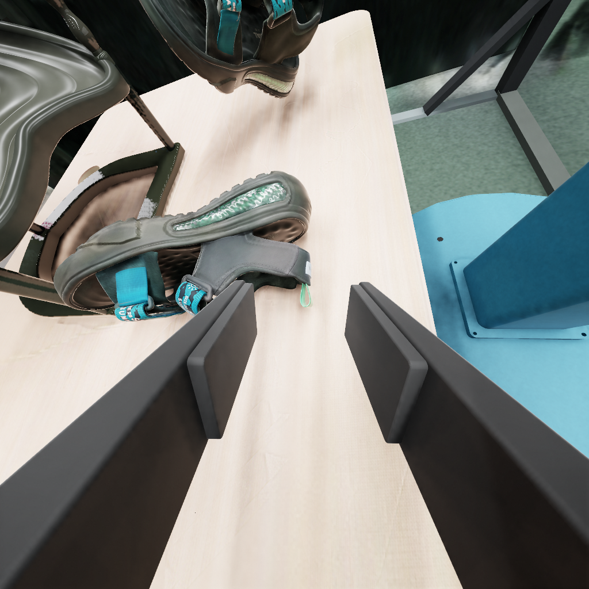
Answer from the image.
Prompt: Is the black sandal at pixel <240, 244> further back in the scene than the shoe rack at pixel <73, 84>? Format: JSON
Response: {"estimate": false}

Prompt: Work out which of the surface at <504, 376> and the surface at <308, 98> is closer to the camera. Format: JSON
Response: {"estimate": "surface at <308, 98>"}

Prompt: How far does the surface at <225, 141> lie from the point of view of this shot? I need it in millimeters. Format: JSON
Response: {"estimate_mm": 276}

Prompt: Distance from the surface at <308, 98> to the shoe rack at pixel <73, 84>? I need it in millimeters. Format: JSON
Response: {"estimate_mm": 257}

Prompt: What is the depth value of the surface at <345, 404>? I need it in millimeters. Format: JSON
Response: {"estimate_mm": 128}

